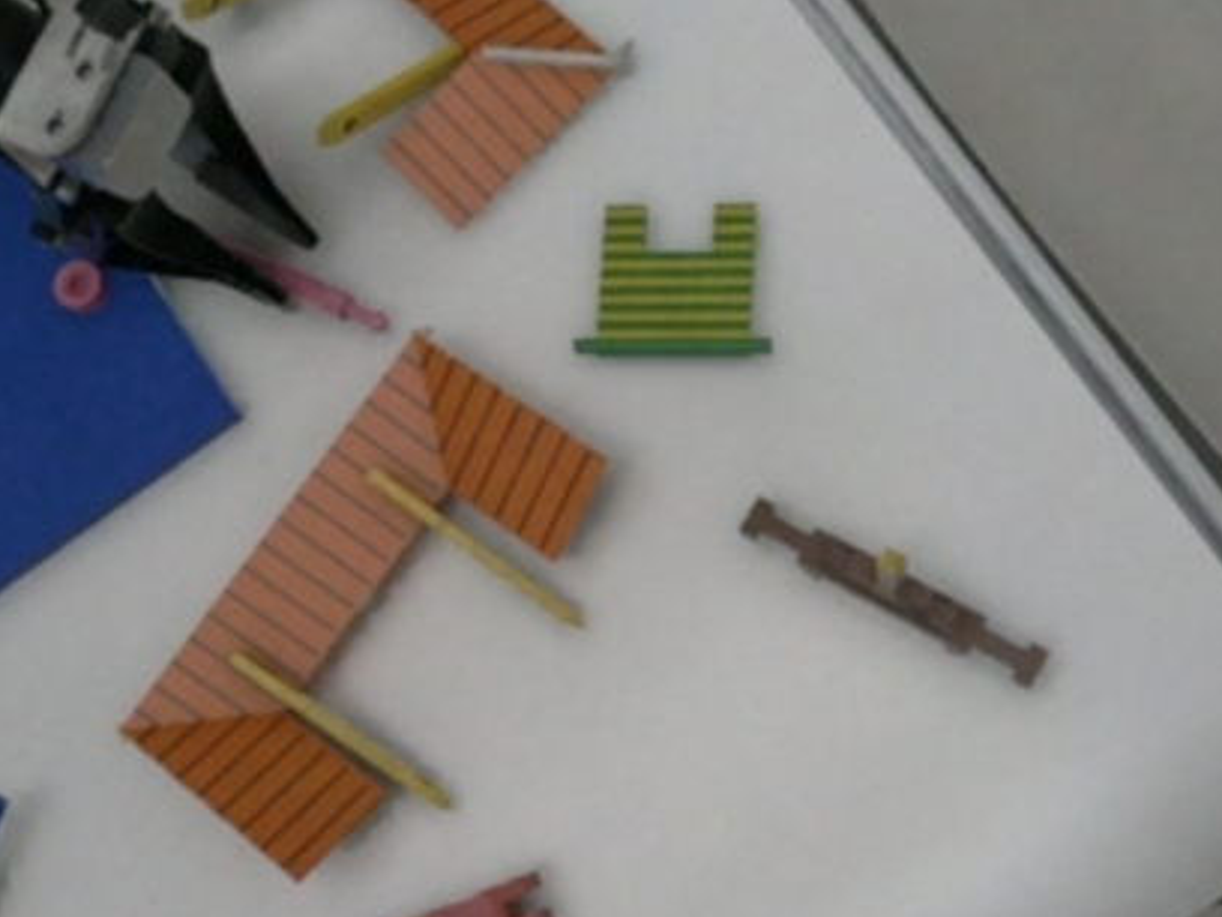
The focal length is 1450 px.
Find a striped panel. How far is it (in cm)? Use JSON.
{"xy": [654, 319], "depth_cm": 62.1}
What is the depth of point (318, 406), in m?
0.645
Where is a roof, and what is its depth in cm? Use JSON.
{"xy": [229, 747], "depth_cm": 58.5}
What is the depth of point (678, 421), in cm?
61.9
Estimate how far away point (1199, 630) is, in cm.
57.3
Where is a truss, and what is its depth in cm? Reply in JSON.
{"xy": [912, 606], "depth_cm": 55.6}
